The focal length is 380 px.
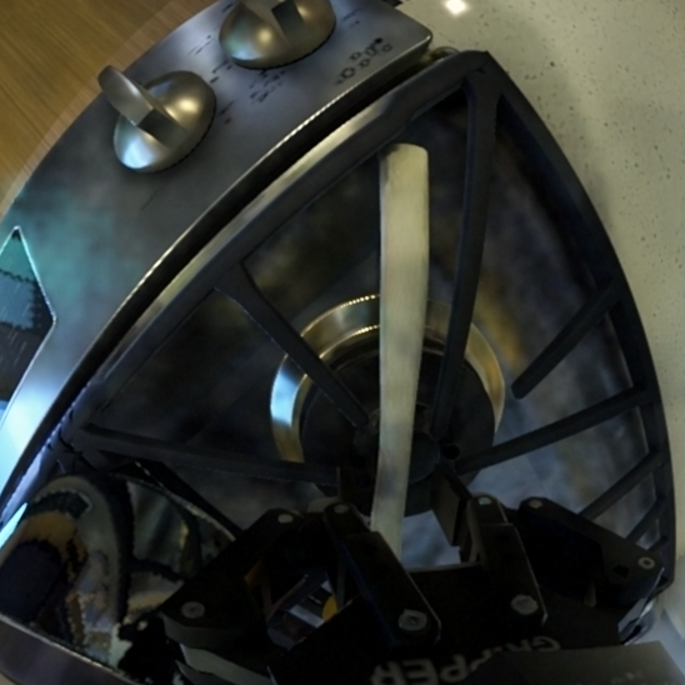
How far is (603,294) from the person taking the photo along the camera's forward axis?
0.480 feet

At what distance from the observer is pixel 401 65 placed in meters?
0.133

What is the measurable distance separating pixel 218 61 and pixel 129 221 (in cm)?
8.9

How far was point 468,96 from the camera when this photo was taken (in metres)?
0.126

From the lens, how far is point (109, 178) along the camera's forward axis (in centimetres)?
15.0

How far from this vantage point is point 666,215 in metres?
0.176

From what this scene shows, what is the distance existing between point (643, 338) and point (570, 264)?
55 millimetres

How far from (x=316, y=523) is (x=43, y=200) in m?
0.227

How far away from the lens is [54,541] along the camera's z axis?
0.329ft

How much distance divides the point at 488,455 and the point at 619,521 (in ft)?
0.750

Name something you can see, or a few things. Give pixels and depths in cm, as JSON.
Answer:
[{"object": "steel pot", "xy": [101, 633], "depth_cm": 7.7}, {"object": "stovetop", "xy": [525, 129], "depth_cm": 12.7}, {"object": "spatula", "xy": [403, 331], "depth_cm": 14.7}, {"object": "range knob", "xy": [184, 99], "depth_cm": 12.6}]

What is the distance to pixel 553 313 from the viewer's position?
0.605ft

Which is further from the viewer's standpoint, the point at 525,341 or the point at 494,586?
the point at 525,341

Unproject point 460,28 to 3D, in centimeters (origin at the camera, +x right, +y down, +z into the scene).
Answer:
(6.6, -16.6, 14.4)

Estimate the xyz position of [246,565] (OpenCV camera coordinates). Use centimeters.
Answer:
(-2.4, 5.7, 8.2)

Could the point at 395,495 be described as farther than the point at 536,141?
Yes

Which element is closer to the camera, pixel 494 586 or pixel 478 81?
pixel 494 586

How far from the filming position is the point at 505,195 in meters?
0.158
